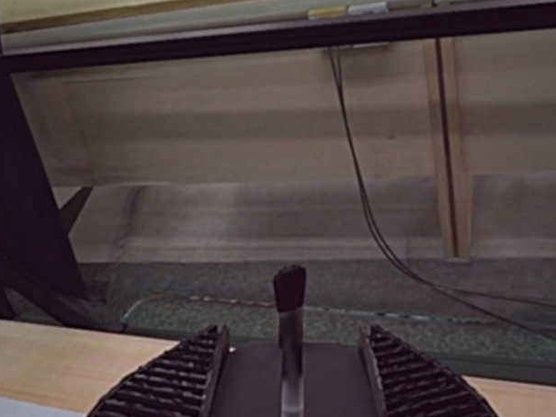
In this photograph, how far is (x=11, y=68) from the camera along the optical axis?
4.172 feet

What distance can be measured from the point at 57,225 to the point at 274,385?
1.445 meters

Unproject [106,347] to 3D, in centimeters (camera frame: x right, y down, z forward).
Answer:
(-15.3, 12.4, 57.9)

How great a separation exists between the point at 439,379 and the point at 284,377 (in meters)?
0.045

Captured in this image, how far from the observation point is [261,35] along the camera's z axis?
1.040 m

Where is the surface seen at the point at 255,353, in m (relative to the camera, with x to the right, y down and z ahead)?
(-0.006, 0.036, 0.162)

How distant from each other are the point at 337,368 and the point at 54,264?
158.2 centimetres

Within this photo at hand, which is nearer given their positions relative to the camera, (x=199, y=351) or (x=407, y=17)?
(x=199, y=351)

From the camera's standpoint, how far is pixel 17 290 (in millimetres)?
1607

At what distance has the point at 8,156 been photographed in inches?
57.61

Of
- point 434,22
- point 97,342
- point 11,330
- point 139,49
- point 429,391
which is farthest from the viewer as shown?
point 139,49

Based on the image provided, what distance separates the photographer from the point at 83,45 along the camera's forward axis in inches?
47.04

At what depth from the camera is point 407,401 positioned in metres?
0.133

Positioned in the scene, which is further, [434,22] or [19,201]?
[19,201]

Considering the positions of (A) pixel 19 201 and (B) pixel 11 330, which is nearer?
(B) pixel 11 330

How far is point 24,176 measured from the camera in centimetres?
147.0

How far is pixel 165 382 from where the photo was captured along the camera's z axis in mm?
139

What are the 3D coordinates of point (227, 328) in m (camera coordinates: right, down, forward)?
(-0.013, 0.030, 0.160)

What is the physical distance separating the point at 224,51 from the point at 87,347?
63.6cm

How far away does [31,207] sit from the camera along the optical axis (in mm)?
1531

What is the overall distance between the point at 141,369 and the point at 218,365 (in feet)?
0.056

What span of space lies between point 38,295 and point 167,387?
1571mm

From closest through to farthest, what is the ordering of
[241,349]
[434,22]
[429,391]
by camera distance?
1. [429,391]
2. [241,349]
3. [434,22]
